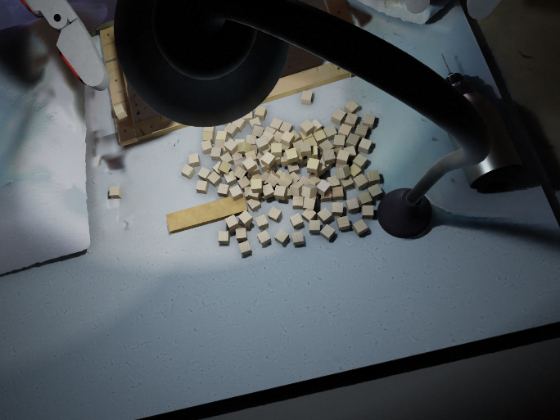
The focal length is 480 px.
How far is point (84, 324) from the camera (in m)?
0.470
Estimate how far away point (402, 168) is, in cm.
45.3
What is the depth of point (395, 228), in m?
0.428
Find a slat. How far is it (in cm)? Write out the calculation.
Location: (189, 219)
Endpoints: (167, 224), (246, 202)
Apparent size = √((246 - 167)² + (224 - 202)²) = 82 px
Physical size ≈ 8.1 cm
Depth = focal length × physical size / apparent size = 480 × 8.1 / 82 = 47.4 cm
